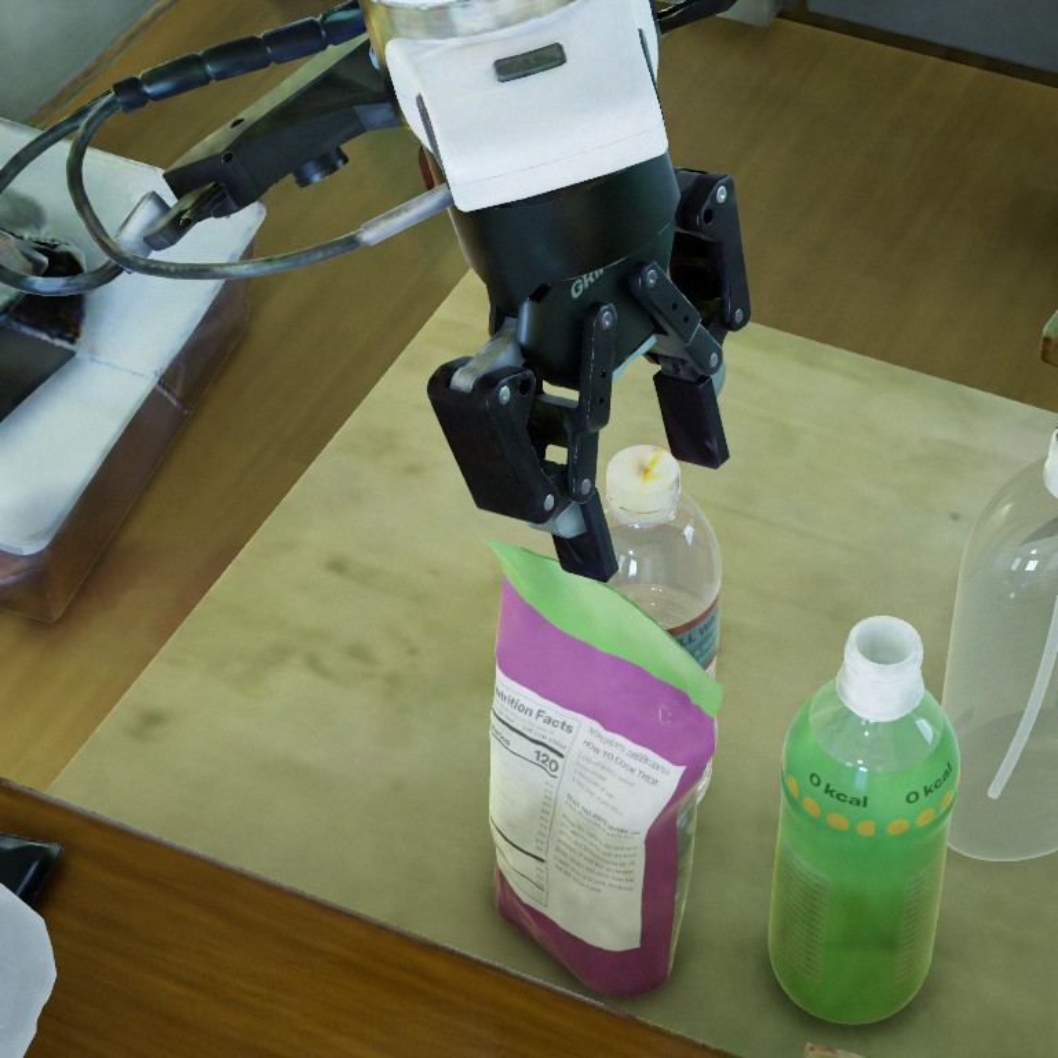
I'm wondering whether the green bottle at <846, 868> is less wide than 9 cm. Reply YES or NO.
YES
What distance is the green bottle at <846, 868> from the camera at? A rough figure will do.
91 cm
